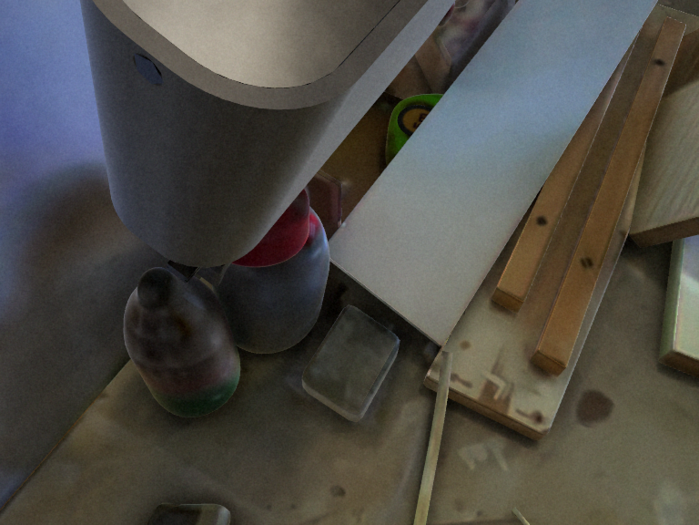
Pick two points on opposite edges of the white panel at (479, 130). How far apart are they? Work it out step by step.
Physical size ≈ 9.5 cm
Endpoints: (436, 103), (549, 174)
Size in pixels = √((549 - 436)² + (174 - 103)²) = 133 px
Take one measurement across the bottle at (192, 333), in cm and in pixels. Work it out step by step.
Physical size ≈ 5.2 cm
Endpoints: (133, 364), (226, 317)
Size in pixels = √((226 - 133)² + (364 - 317)²) = 104 px
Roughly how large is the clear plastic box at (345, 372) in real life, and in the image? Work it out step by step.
Physical size ≈ 6.0 cm
Endpoints: (325, 405), (378, 322)
Size in pixels = √((378 - 325)² + (405 - 322)²) = 98 px
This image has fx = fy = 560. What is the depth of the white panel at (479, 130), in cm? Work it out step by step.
Distance from the camera = focal length · physical size / size in pixels = 560 · 9.5 / 133 = 40.0 cm
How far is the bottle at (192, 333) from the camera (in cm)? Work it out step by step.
Distance from the camera = focal length · physical size / size in pixels = 560 · 5.2 / 104 = 28.0 cm
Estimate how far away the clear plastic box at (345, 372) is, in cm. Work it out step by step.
Distance from the camera = focal length · physical size / size in pixels = 560 · 6.0 / 98 = 34.3 cm
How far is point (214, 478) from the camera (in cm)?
32.5
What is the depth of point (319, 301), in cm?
33.8
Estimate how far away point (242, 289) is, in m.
0.294
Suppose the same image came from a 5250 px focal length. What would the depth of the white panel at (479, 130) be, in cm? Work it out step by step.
Distance from the camera = focal length · physical size / size in pixels = 5250 · 9.5 / 133 = 375.0 cm
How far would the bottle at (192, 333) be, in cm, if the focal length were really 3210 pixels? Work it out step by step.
Distance from the camera = focal length · physical size / size in pixels = 3210 · 5.2 / 104 = 160.5 cm
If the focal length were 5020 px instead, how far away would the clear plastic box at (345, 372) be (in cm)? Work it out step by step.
Distance from the camera = focal length · physical size / size in pixels = 5020 · 6.0 / 98 = 307.3 cm
